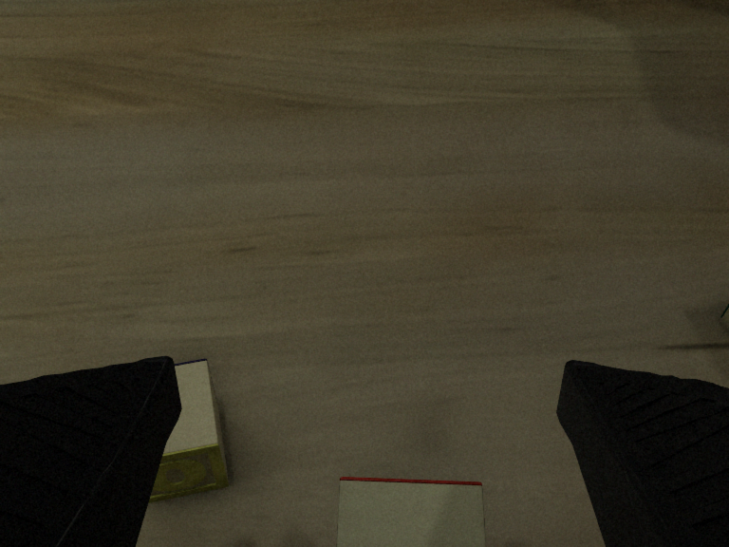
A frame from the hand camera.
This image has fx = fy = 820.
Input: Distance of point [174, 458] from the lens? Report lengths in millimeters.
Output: I'd say 233 millimeters.
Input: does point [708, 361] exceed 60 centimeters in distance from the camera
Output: no
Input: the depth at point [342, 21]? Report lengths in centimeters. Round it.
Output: The depth is 41 centimeters.
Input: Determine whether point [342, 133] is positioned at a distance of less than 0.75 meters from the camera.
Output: yes
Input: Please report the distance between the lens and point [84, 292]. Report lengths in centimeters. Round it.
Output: I'd estimate 30 centimeters.
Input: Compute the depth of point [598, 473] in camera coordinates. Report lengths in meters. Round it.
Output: I'd estimate 0.13 meters.
